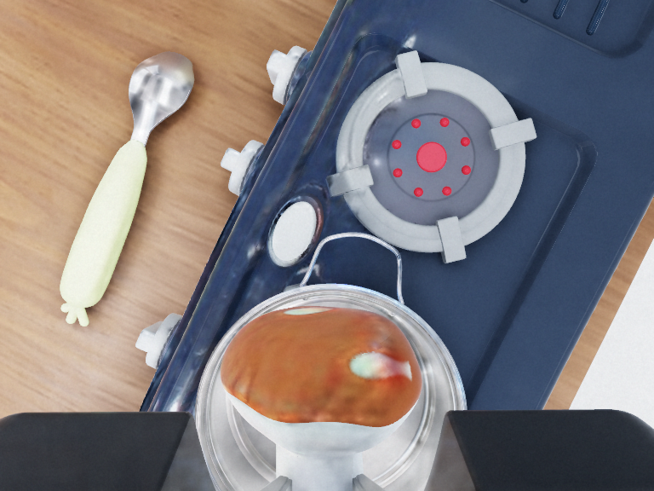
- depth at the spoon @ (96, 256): 9.8 inches.
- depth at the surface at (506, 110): 8.5 inches.
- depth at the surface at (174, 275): 10.4 inches.
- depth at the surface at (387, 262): 8.8 inches.
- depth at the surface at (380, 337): 4.9 inches.
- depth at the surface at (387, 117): 8.6 inches.
